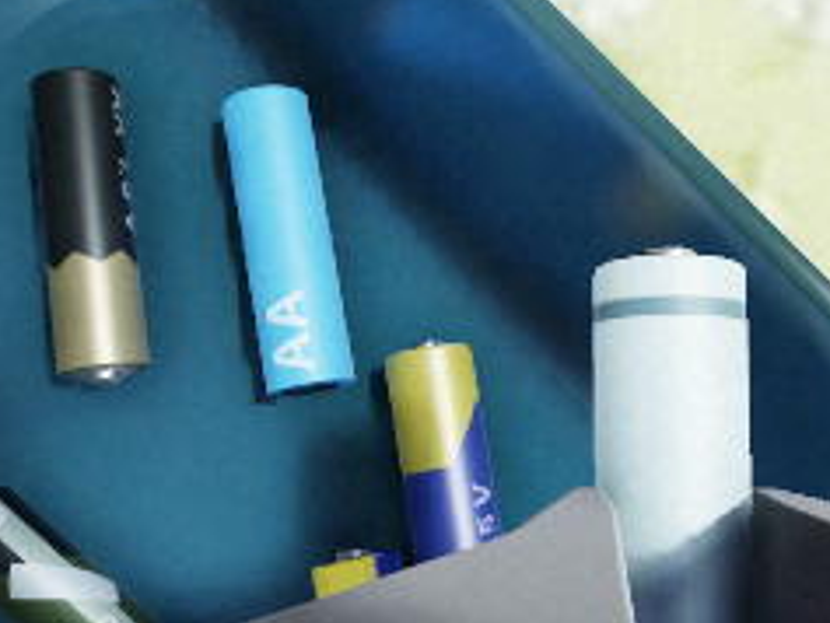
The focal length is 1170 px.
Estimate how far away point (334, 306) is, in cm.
18.6
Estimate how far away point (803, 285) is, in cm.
13.9
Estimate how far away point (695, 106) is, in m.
0.206
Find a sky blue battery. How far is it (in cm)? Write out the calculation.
Position in the image: (281, 246)
Opposite edges: (260, 87), (312, 395)
Apparent span = √((312 - 260)² + (395 - 87)²) = 312 px
Actual span ≈ 5.0 cm
Depth = focal length × actual span / apparent span = 1170 × 5.0 / 312 = 18.8 cm
